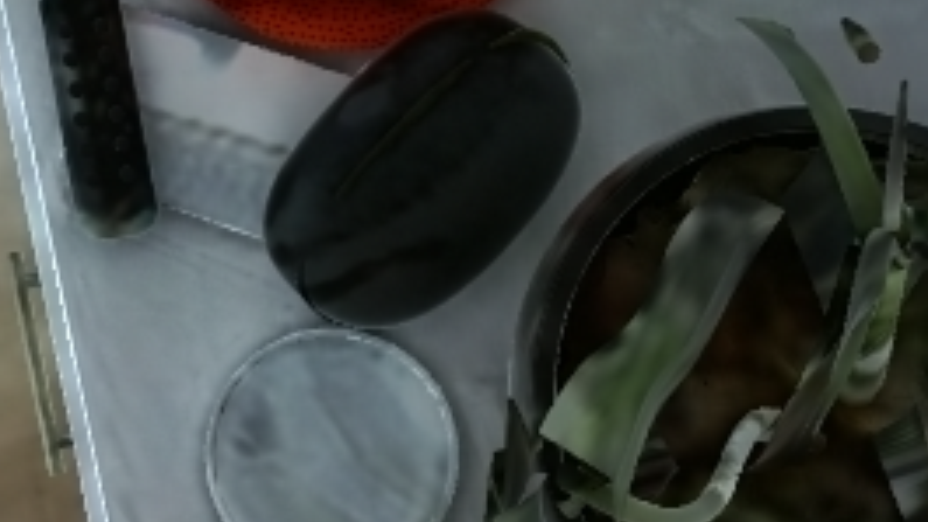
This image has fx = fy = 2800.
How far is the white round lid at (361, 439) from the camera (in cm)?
127.2
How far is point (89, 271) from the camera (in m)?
1.292
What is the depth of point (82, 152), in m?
1.275
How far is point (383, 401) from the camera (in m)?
1.269
